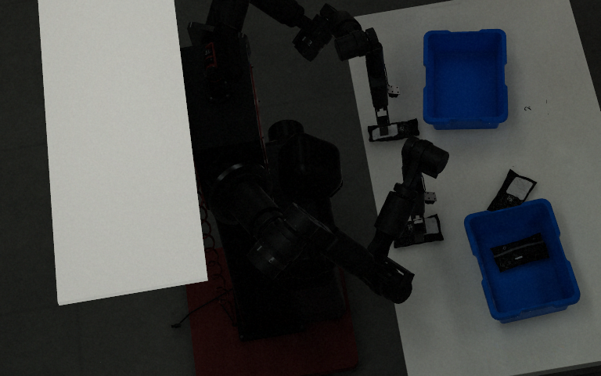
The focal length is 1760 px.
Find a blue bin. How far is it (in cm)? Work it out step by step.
Position in the image: (455, 90)
Edges: (425, 79), (504, 79)
Apparent span = 504 - 425 = 79 px
Physical span ≈ 21.5 cm
Distance = focal length * physical span / apparent span = 1760 * 21.5 / 79 = 479.0 cm
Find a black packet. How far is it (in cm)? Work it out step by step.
Position in the image: (538, 251)
Edges: (494, 260), (546, 244)
Apparent span = sqrt((546 - 494)^2 + (260 - 244)^2) = 54 px
Physical span ≈ 14.0 cm
Distance = focal length * physical span / apparent span = 1760 * 14.0 / 54 = 456.3 cm
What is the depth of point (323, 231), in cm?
405.6
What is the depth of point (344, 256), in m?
4.116
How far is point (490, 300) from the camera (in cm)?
439.0
